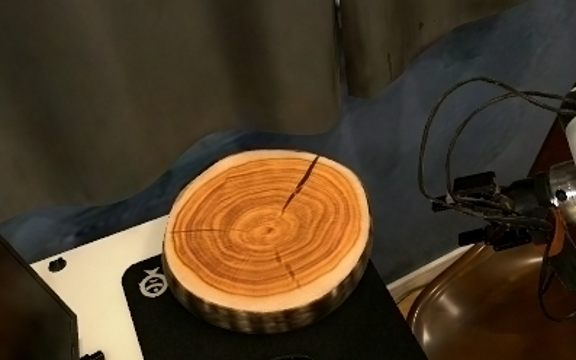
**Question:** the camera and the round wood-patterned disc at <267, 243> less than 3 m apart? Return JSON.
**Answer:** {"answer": true}

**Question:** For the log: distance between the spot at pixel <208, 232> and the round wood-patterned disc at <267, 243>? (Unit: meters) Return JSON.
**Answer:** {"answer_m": 0.11}

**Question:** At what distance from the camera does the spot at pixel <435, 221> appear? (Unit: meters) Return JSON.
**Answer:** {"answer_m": 2.13}

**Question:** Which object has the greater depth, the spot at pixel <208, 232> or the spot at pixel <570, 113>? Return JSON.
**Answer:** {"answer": "spot at pixel <208, 232>"}

